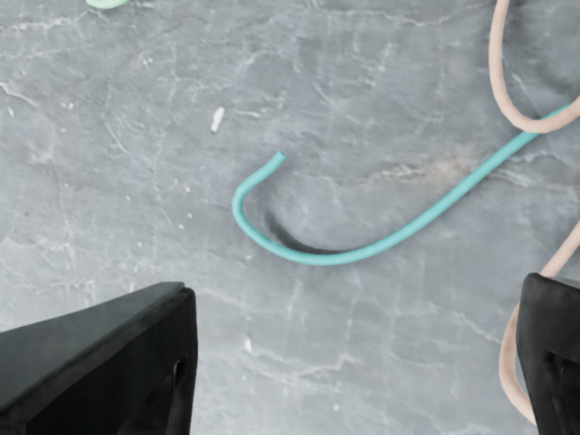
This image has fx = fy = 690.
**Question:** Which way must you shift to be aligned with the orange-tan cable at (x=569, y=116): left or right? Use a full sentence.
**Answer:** To bring the tool in line with the orange-tan cable at (x=569, y=116), nudge it right.

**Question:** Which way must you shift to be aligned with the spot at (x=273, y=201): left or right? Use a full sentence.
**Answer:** To bring the tool in line with the spot at (x=273, y=201), nudge it left.

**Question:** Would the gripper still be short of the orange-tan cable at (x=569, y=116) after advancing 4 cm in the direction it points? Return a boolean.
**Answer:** True

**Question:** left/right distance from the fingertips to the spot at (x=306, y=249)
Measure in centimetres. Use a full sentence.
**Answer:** Relative to the jaws, the side-to-side position of the spot at (x=306, y=249) is 0.5 cm to the left.

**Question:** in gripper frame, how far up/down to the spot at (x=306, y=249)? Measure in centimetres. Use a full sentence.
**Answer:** The up/down offset of the spot at (x=306, y=249) from the tool axis, in the gripper frame, is 4.6 cm down.

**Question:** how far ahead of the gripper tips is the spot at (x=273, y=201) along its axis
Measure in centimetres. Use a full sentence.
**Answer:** The spot at (x=273, y=201) lies ahead of the gripper tips, along the gripper axis, by 12.9 cm.

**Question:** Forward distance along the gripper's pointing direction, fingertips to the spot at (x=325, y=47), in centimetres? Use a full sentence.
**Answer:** Along the tool axis, the spot at (x=325, y=47) sits beyond the tool tip by 14.5 cm.

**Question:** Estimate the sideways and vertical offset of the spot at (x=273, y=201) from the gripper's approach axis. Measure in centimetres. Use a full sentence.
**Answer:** Aligning the claw with the spot at (x=273, y=201) in gripper coordinates takes 1.7 cm to the left and 3.2 cm down.

